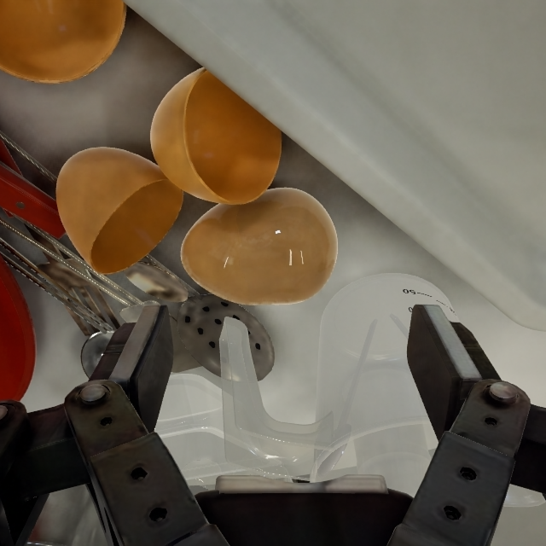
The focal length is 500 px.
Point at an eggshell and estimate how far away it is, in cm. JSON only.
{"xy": [119, 193], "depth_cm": 16.6}
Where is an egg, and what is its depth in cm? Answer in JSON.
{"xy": [263, 262], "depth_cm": 17.8}
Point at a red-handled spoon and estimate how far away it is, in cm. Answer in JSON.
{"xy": [44, 214], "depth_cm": 19.6}
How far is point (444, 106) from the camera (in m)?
0.180
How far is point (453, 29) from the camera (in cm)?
16.3
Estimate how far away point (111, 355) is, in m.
0.130
